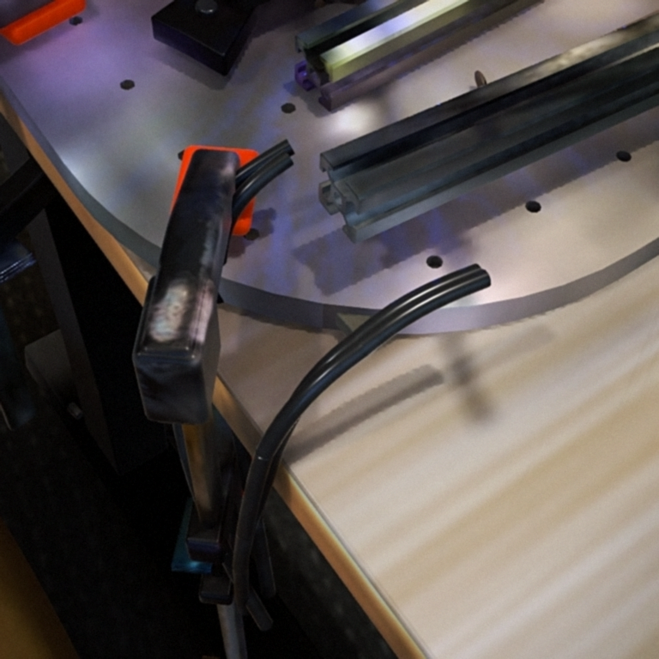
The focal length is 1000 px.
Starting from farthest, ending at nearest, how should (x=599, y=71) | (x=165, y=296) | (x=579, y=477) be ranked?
(x=599, y=71) > (x=579, y=477) > (x=165, y=296)

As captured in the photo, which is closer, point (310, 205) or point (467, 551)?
point (467, 551)

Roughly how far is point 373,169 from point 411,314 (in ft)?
0.143

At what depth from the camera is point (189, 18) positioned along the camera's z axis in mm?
341

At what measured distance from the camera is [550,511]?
0.271 m

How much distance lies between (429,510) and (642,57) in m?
0.151

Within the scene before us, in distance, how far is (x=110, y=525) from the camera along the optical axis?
104.8 cm

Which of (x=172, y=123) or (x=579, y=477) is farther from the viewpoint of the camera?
(x=172, y=123)

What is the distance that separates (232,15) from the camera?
0.343 metres

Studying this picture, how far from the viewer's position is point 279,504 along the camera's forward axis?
1070 millimetres

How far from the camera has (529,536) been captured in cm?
26.7

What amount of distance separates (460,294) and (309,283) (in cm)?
5.4

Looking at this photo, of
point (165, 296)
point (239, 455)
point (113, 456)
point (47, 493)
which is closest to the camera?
point (165, 296)

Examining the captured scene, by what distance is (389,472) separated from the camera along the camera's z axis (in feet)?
0.907

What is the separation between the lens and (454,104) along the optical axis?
28.8cm

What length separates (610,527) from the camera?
269 millimetres

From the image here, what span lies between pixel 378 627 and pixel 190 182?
0.436 feet

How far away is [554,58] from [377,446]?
5.03 inches

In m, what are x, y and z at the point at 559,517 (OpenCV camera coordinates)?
(0.062, 0.051, 0.270)

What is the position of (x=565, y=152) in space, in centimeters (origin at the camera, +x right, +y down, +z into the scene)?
(7.8, -5.9, 33.2)

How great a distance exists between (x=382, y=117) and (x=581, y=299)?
0.296 ft

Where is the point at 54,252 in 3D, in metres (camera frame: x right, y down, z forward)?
(-0.195, -0.054, 0.711)

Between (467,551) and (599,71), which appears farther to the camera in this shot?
(599,71)
